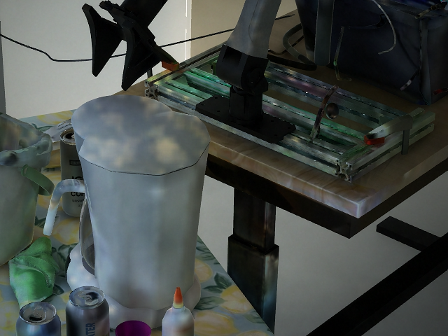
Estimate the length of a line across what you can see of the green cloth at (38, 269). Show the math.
True size ~ 8.9 cm
Opposite edges: (9, 281), (56, 263)
Size in pixels = sqrt((56 - 9)**2 + (281 - 263)**2) = 50 px
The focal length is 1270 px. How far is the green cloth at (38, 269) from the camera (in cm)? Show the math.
Distance = focal length * true size / size in pixels = 1270 * 8.9 / 50 = 226.1 cm
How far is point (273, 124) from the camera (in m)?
2.382
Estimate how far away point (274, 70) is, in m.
2.597
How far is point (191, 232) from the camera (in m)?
1.971
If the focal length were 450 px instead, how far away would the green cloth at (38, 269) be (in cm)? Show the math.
Distance = focal length * true size / size in pixels = 450 * 8.9 / 50 = 80.1 cm
